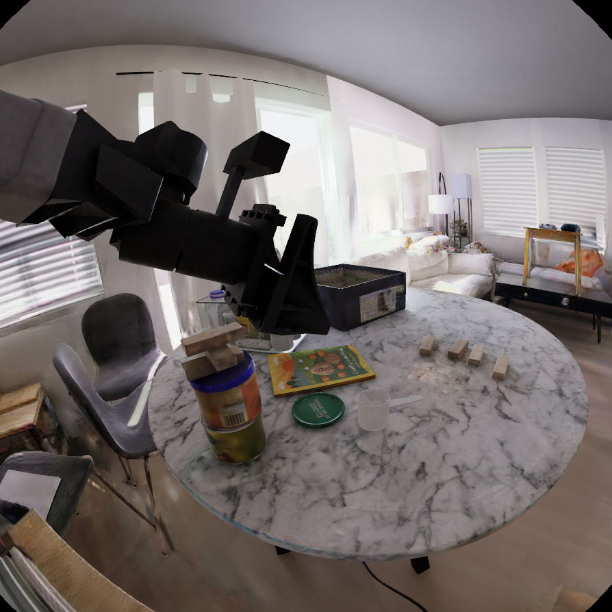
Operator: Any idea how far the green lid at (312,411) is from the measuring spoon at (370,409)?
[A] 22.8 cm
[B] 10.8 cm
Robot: B
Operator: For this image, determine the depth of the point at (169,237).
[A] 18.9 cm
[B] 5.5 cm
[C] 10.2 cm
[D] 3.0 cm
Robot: A
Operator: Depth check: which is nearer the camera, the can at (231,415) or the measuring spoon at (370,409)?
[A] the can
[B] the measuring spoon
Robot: A
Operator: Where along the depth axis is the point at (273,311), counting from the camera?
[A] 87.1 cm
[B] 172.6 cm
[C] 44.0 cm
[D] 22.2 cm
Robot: D
